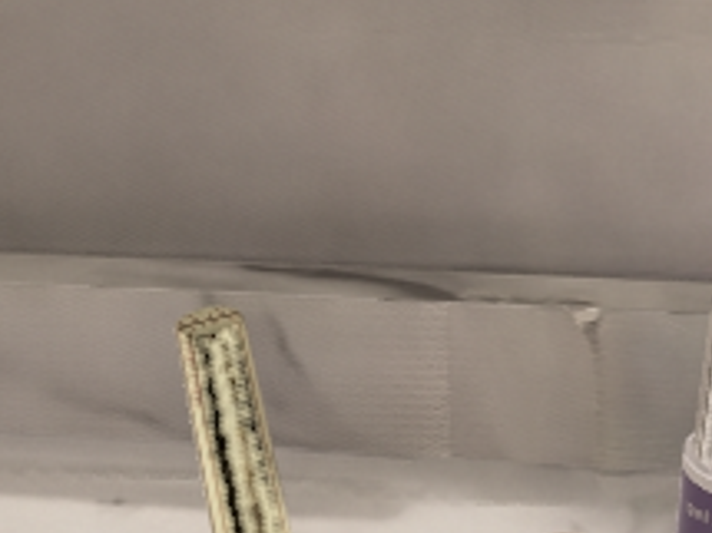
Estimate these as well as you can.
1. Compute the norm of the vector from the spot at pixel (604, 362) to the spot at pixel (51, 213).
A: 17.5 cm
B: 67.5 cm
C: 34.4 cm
A
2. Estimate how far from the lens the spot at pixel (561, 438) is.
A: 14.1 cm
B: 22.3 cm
B
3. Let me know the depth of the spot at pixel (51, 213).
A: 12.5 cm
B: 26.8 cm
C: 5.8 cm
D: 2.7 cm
B
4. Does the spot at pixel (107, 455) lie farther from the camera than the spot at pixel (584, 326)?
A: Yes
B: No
A
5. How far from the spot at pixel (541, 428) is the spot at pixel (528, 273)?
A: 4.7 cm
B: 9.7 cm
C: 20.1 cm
A
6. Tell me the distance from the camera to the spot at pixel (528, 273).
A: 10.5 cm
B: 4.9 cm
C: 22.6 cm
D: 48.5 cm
C
